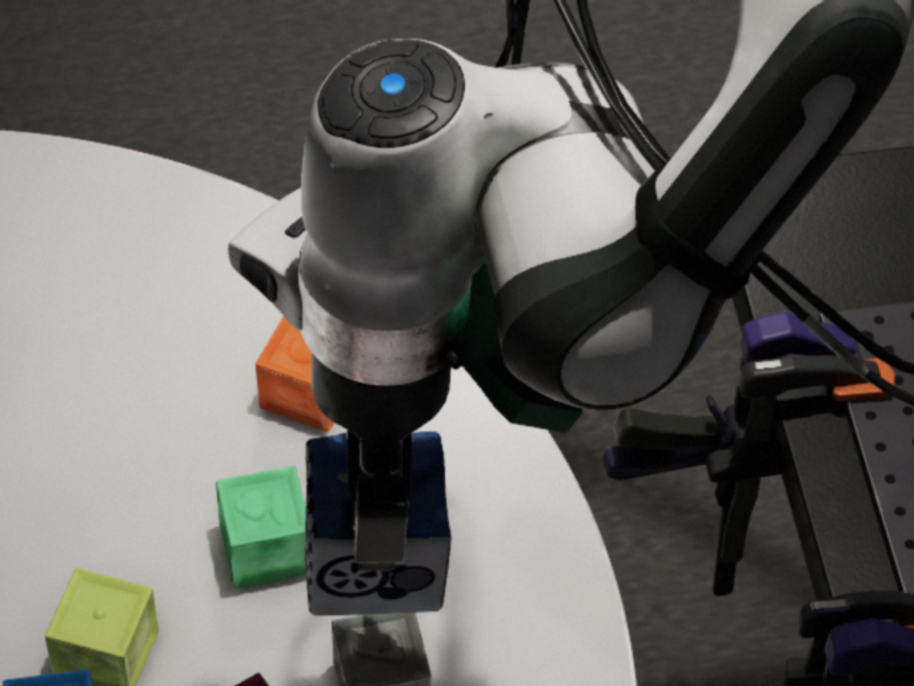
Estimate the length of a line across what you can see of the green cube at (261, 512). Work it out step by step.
True size ≈ 7.4 cm
Endpoints: (253, 472), (275, 580)
Size in pixels = sqrt((275 - 253)^2 + (580 - 472)^2) = 110 px
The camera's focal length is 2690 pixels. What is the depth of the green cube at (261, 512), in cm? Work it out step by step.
Depth = focal length * true size / size in pixels = 2690 * 7.4 / 110 = 181.0 cm
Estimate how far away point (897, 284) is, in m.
1.848
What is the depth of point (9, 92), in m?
3.025
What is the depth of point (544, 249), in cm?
126.6
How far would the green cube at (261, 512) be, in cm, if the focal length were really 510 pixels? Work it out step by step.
Depth = focal length * true size / size in pixels = 510 * 7.4 / 110 = 34.3 cm
